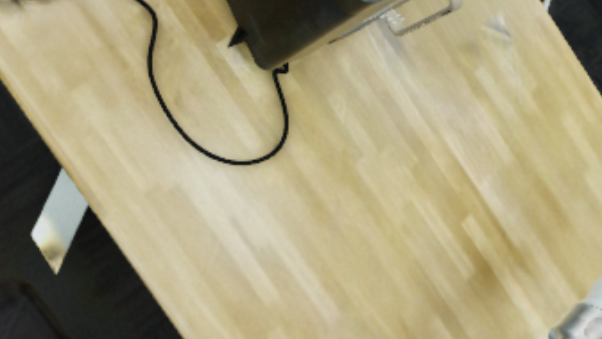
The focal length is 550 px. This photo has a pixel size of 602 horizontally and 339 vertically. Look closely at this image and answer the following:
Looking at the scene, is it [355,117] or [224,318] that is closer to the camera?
[224,318]

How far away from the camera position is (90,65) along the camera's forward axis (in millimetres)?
757

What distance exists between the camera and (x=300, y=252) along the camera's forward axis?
0.874 m

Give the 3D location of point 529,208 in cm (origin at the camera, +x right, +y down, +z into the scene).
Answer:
(40.1, 6.6, 106.8)

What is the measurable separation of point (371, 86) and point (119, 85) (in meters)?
0.421

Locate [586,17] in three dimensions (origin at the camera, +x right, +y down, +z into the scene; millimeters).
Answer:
(1077, -593, 2248)

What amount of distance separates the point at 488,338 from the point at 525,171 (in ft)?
0.992

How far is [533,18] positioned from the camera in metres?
1.112

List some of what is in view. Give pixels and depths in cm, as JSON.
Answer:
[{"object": "black coffee maker", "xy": [291, 4], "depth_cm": 69.7}]

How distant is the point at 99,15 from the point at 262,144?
1.025 ft

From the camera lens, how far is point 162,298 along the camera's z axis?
780mm

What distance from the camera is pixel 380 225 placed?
0.937m

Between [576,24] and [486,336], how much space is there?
1642 millimetres

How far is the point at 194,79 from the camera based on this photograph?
82.1cm

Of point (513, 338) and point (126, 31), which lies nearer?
point (126, 31)

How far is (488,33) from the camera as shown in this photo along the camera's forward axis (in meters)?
1.064

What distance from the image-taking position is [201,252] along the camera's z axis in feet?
2.653
